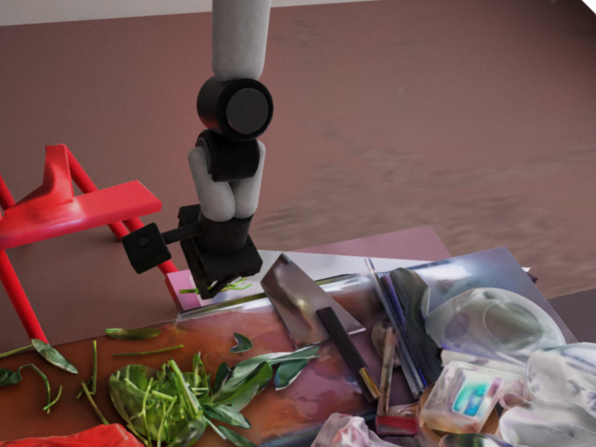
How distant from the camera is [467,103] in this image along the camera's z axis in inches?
116.75

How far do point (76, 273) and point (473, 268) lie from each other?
1.027 metres

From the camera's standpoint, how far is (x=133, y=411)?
3.785 ft

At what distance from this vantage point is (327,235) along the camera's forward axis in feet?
8.078

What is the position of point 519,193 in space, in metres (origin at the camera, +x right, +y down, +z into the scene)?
(0.574, -0.077, 2.737)

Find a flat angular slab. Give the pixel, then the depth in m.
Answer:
[286, 276], 1.365 m

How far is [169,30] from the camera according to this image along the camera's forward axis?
9.465ft

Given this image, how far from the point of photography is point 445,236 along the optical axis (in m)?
2.554

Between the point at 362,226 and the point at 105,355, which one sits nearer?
the point at 105,355

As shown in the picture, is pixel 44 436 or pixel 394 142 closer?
pixel 44 436

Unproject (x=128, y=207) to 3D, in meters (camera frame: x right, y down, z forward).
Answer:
(-0.294, -0.028, 1.825)

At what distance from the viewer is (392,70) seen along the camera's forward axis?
2.995m

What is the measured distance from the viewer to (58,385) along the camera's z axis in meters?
1.173

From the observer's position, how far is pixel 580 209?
2750 mm

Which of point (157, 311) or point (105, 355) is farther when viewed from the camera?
point (157, 311)

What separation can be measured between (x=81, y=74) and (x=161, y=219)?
526 mm

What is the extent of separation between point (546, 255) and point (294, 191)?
63.9 centimetres

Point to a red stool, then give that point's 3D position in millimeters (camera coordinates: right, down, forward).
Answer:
[55, 199], at (-414, -41, 1799)

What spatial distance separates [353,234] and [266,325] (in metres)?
1.196
